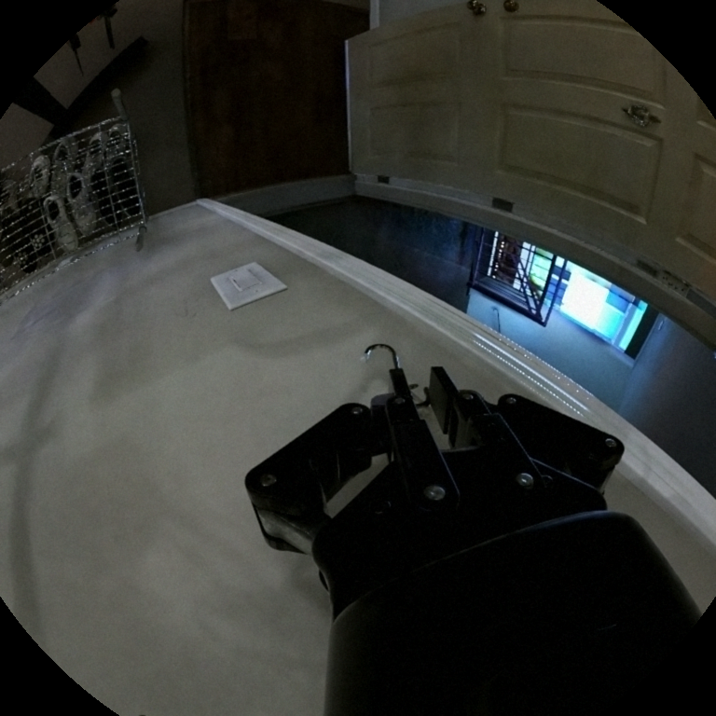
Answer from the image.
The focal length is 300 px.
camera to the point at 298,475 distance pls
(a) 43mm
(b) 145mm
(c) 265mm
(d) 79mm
d

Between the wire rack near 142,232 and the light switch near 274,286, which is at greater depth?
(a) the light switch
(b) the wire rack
b

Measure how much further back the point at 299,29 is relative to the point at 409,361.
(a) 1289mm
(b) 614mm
b

